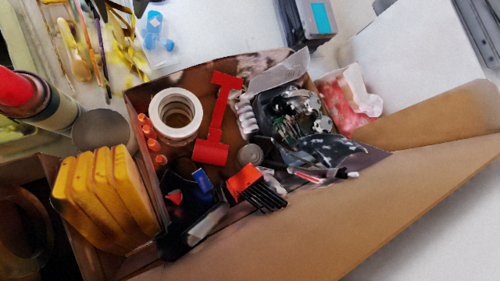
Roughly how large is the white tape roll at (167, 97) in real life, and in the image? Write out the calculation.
Physical size ≈ 7.7 cm
Edge pixels: (157, 94), (195, 132)
Apparent size = √((195 - 157)² + (132 - 94)²) = 54 px
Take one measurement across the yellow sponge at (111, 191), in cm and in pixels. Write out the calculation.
Physical size ≈ 11.9 cm
Edge pixels: (93, 151), (134, 239)
Apparent size = √((134 - 93)² + (239 - 151)²) = 97 px
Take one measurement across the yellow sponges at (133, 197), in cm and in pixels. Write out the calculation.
Physical size ≈ 11.9 cm
Edge pixels: (114, 146), (148, 235)
Apparent size = √((148 - 114)² + (235 - 146)²) = 95 px
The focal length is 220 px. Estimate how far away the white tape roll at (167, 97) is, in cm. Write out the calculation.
Depth = focal length · physical size / apparent size = 220 · 7.7 / 54 = 31.4 cm
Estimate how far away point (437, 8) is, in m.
0.325
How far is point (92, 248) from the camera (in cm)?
26.7
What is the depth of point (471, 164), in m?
0.164
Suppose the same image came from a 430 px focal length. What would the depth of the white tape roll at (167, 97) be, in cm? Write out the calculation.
Depth = focal length · physical size / apparent size = 430 · 7.7 / 54 = 61.3 cm
